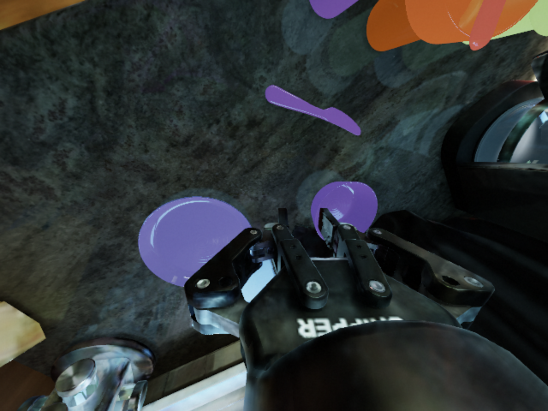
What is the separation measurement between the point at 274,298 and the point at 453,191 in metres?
0.521

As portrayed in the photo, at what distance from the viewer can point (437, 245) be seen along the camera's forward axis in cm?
39.3

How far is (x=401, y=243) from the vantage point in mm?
106

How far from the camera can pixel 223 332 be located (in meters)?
0.082

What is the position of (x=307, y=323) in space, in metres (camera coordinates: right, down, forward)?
(0.012, 0.042, 0.063)

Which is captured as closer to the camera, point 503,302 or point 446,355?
point 446,355

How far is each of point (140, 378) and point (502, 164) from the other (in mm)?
827

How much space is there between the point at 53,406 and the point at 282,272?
463 mm

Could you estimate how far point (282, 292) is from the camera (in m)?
0.076

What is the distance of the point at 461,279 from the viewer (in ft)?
0.261

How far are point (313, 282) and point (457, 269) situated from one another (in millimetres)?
75

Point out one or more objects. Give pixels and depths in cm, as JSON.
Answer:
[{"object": "purple plastic utensil", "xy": [289, 99], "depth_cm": 25.9}, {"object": "coral red plastic utensil", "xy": [490, 8], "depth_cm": 14.3}, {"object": "coffee maker", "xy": [521, 193], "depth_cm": 28.2}]

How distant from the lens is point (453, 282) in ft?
0.263

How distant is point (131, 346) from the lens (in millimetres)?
368

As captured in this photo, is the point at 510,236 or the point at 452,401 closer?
the point at 452,401

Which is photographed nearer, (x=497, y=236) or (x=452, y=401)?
(x=452, y=401)

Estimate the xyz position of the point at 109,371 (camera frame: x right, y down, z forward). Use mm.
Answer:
(-321, 323, 344)

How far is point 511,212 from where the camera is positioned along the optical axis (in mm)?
318
